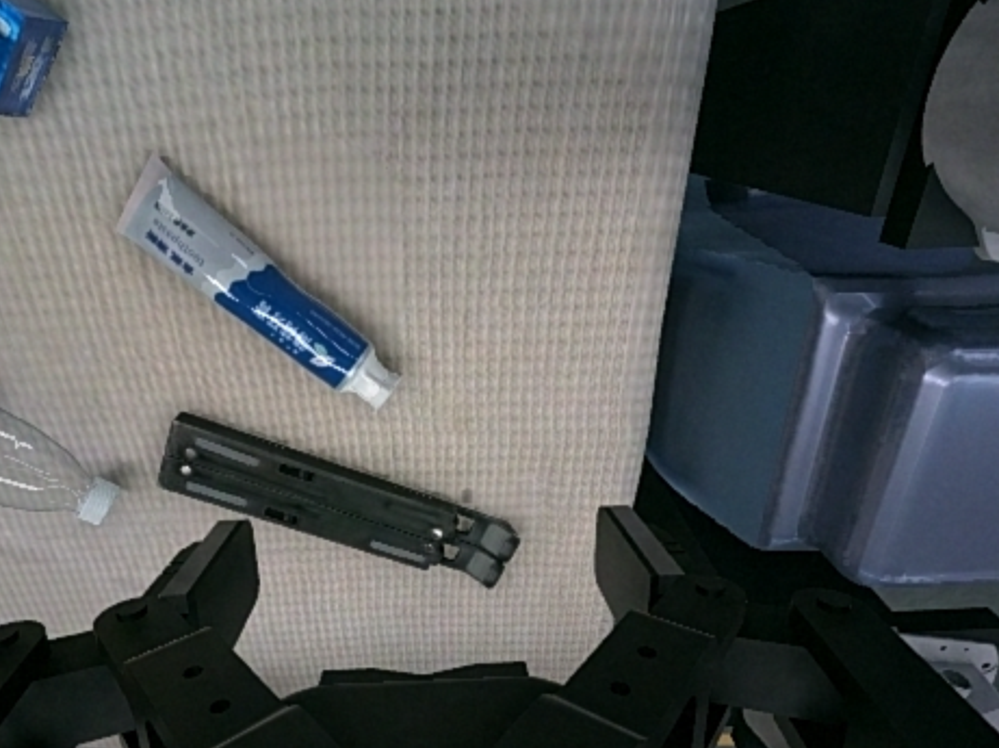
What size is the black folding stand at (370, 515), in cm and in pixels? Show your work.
True size ≈ 27.3 cm
Edges: (164, 447), (506, 561)
Apparent size = √((506 - 164)² + (561 - 447)²) = 360 px
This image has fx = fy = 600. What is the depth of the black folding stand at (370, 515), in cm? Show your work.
Depth = focal length × true size / apparent size = 600 × 27.3 / 360 = 45.5 cm
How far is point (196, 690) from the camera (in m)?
0.077
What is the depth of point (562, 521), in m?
0.486
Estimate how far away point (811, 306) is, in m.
0.466
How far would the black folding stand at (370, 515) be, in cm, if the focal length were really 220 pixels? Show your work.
Depth = focal length × true size / apparent size = 220 × 27.3 / 360 = 16.7 cm
